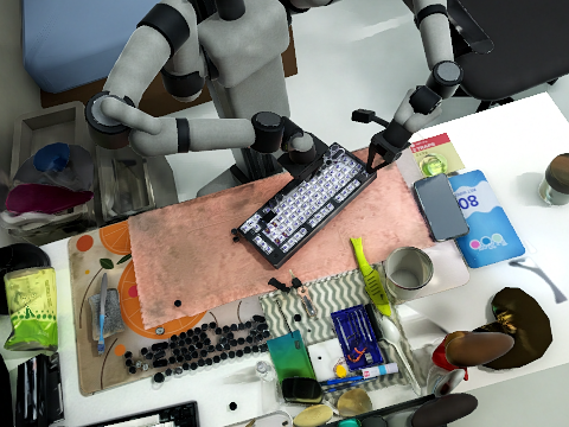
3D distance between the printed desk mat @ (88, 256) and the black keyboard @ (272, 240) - 46.6 cm
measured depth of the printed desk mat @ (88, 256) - 121.3 cm
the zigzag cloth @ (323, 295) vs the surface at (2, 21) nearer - the zigzag cloth @ (323, 295)
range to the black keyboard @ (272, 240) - 115.3 cm
